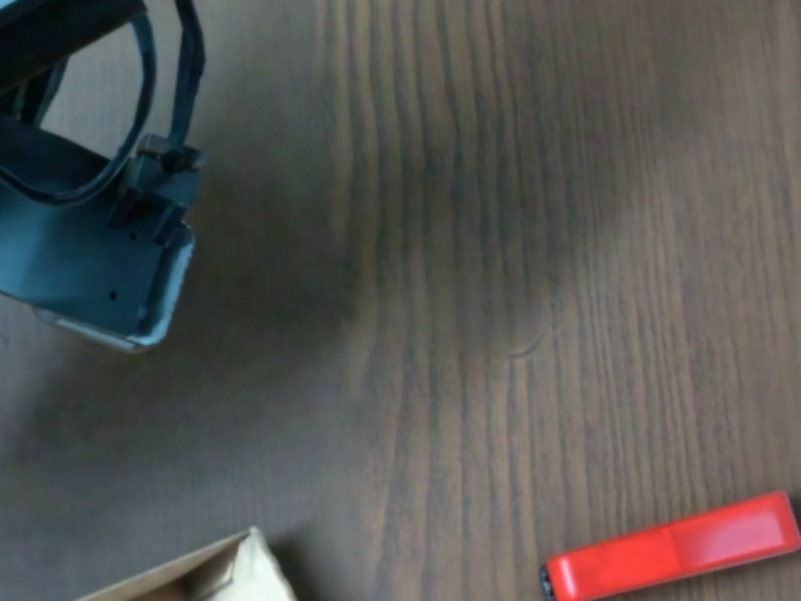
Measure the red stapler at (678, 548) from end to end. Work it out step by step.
True span ~ 10.2 cm
Endpoints: (540, 585), (793, 519)
Apparent span = sqrt((793 - 540)**2 + (585 - 519)**2) = 261 px
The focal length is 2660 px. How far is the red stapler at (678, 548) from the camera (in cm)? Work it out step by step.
Distance = focal length * true span / apparent span = 2660 * 10.2 / 261 = 104.0 cm
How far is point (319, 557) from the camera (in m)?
1.052
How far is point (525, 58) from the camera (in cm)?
111.1
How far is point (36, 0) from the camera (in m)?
0.737
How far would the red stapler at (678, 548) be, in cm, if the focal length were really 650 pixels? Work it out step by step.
Distance = focal length * true span / apparent span = 650 * 10.2 / 261 = 25.4 cm
